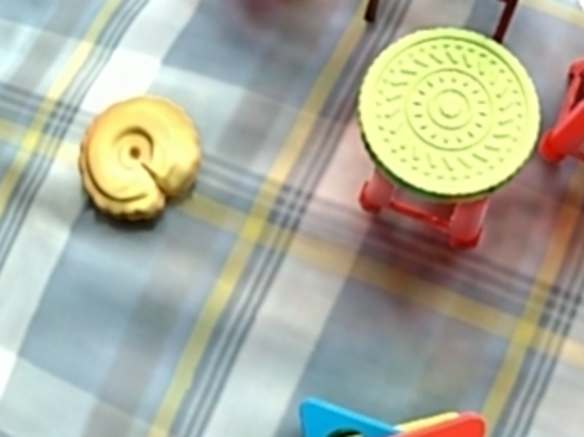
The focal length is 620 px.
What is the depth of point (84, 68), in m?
0.198
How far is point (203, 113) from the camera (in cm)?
19.5
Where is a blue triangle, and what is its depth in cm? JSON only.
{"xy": [317, 415], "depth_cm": 15.4}
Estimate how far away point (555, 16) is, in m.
0.202
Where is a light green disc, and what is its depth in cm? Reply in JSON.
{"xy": [463, 113], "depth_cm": 14.5}
